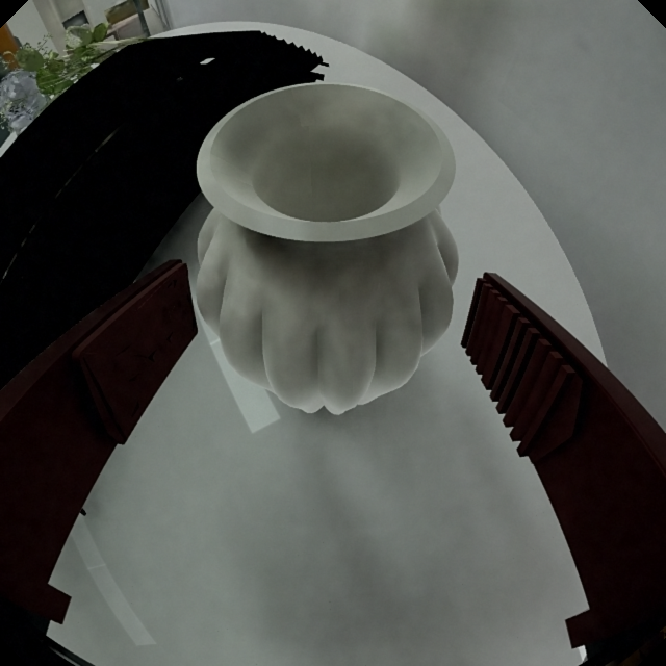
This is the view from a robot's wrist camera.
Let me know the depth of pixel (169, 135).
12.1 centimeters.
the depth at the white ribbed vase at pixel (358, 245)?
3.8 centimeters.
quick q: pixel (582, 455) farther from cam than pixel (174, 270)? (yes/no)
No.
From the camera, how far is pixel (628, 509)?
2.2 centimeters.
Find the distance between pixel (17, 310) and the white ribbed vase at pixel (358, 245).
14.5 centimeters.
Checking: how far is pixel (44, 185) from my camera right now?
9.2 centimeters.
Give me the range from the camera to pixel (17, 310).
8.3 centimeters.
